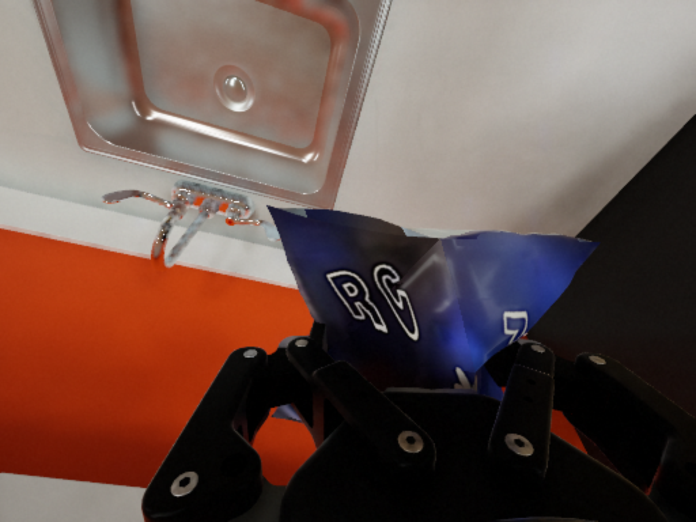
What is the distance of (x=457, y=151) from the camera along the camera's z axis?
52.1cm

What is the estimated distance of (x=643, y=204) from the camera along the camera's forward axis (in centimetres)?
52.0

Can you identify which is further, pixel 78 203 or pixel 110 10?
pixel 78 203

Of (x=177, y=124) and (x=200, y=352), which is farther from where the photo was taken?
(x=177, y=124)

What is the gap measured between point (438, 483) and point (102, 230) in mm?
725

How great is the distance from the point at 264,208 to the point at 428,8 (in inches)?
16.67

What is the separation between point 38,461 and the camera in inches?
12.87

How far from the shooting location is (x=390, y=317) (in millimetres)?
121

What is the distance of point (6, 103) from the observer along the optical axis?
0.488 meters

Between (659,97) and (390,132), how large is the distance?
42.0 cm

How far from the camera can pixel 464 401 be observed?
0.090 m

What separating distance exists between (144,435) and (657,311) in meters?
0.769

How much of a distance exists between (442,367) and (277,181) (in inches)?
21.23

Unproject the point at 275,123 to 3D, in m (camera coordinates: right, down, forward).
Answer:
(-0.150, -0.284, 0.602)

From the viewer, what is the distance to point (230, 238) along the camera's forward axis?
657 mm

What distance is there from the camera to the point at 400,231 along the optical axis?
11.0cm

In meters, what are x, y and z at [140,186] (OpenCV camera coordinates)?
(-0.412, -0.147, 0.582)

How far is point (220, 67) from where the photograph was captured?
54.2 cm

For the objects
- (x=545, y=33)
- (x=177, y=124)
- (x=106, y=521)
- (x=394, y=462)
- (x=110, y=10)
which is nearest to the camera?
(x=394, y=462)

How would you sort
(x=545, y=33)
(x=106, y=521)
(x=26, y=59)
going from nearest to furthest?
1. (x=106, y=521)
2. (x=545, y=33)
3. (x=26, y=59)

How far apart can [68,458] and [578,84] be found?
84.7 cm

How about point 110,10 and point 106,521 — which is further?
point 110,10

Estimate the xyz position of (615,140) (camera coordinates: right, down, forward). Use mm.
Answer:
(460, -207, 503)
